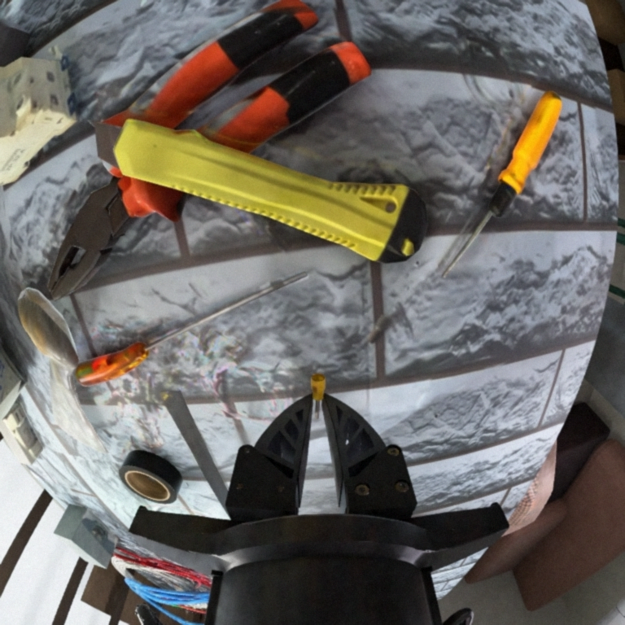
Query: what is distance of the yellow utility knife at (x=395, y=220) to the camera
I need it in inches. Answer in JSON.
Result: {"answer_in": 5.3}
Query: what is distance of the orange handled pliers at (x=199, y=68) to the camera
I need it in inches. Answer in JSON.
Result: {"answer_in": 3.8}
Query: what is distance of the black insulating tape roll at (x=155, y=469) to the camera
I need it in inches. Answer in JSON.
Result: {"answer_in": 8.0}
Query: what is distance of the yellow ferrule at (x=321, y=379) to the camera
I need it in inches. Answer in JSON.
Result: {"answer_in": 6.8}
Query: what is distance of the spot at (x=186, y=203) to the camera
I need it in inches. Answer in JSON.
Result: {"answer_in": 5.6}
